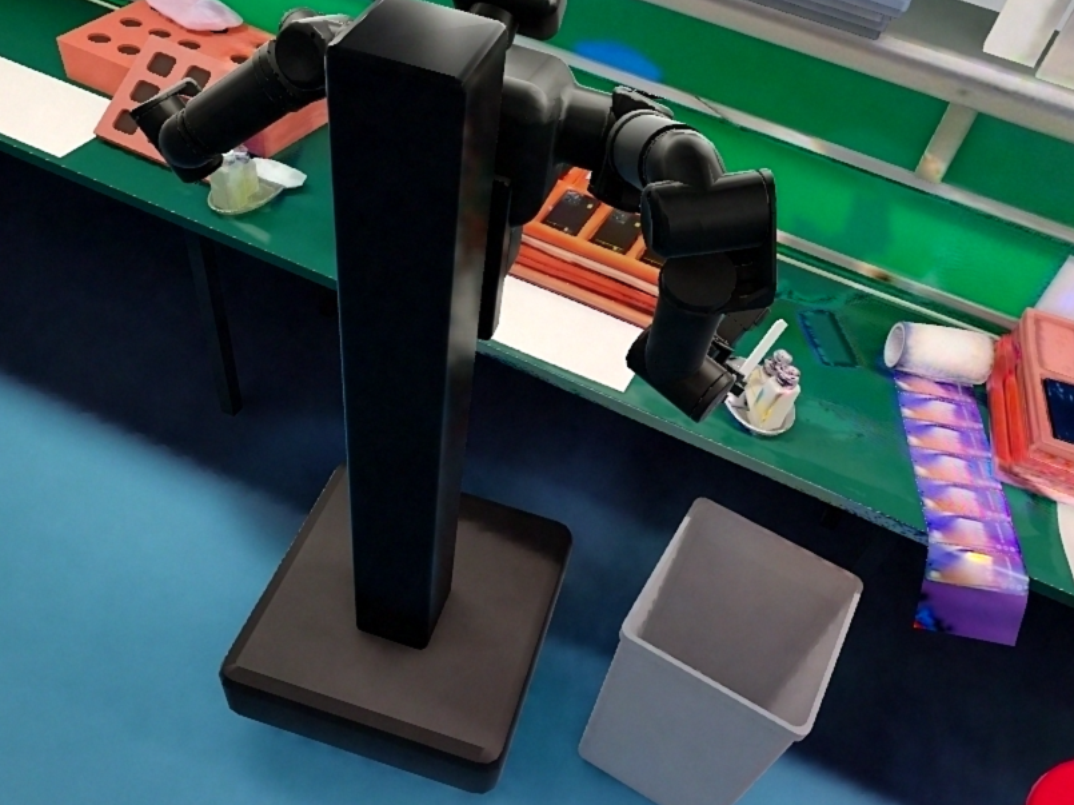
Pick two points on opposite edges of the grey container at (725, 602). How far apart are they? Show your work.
Physical size ≈ 34.8 cm
Edge pixels: (623, 622), (813, 721)
Size in the image = √((813 − 623)² + (721 − 622)²) = 214 px
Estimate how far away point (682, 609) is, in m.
1.95
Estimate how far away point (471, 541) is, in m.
1.91
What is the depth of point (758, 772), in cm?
156.1
